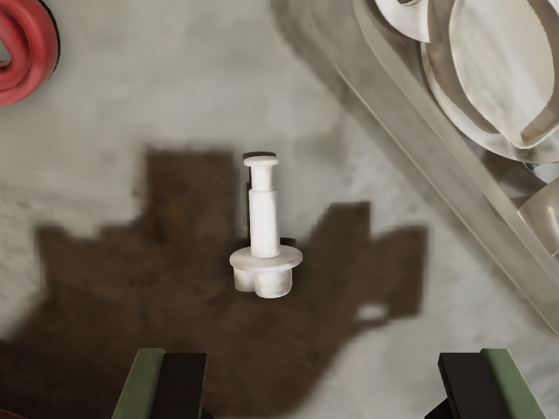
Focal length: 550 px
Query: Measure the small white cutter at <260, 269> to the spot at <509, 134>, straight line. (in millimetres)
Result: They're about 73mm apart.
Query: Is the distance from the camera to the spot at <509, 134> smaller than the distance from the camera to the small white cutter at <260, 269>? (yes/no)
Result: yes
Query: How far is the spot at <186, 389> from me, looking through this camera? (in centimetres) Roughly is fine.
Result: Its depth is about 9cm.
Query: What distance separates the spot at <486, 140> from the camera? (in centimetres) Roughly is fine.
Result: It's roughly 15cm from the lens.
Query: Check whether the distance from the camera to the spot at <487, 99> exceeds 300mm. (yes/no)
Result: no
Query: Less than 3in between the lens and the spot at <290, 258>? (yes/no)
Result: no
